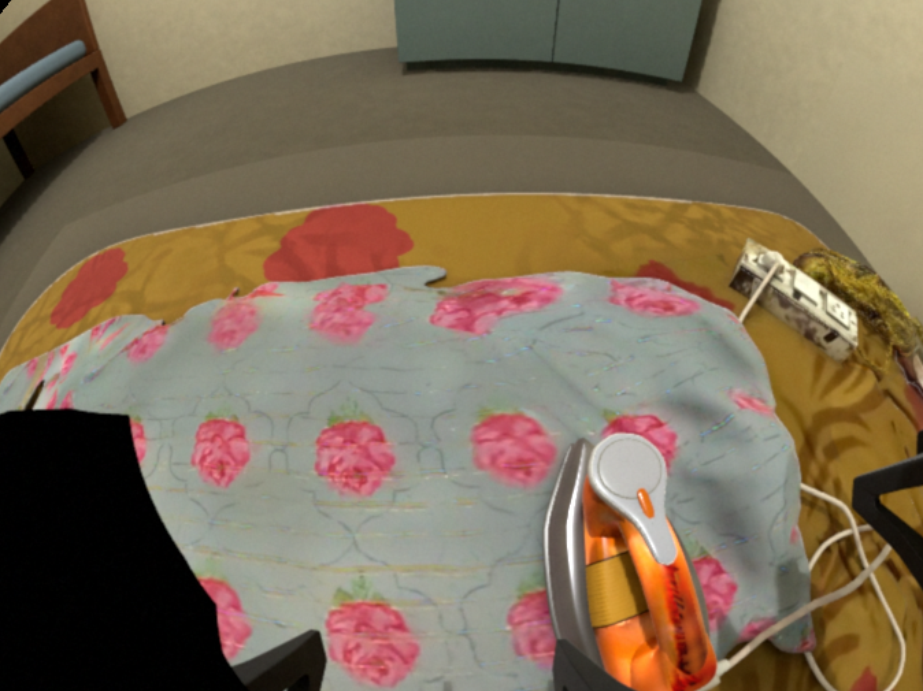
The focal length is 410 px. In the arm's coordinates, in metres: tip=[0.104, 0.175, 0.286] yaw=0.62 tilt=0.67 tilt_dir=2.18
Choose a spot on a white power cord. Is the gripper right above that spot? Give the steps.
White power cord: at (886, 550)
Spot straight below the gripper: (456, 624)
Offset right in the image: about 0.310 m
Offset up in the image: about -0.004 m
Image right, in the arm's axes = (cos(yaw), sin(yaw)) = (cos(0.62), sin(0.62)) = (0.814, 0.581)
Image up, in the arm's axes = (-sin(yaw), cos(yaw)) = (-0.581, 0.814)
Move = offset right * image right + offset up * image up = 0.310 * (0.814, 0.581) + (-0.004) * (-0.581, 0.814) = (0.255, 0.177) m
Target = tip + move = (0.104, 0.175) + (0.255, 0.177) = (0.359, 0.352) m
Distance to move = sqrt(0.255^2 + 0.177^2) = 0.310 m
Lined up (within 0.02 m)? 0.310 >= 0.02, so no
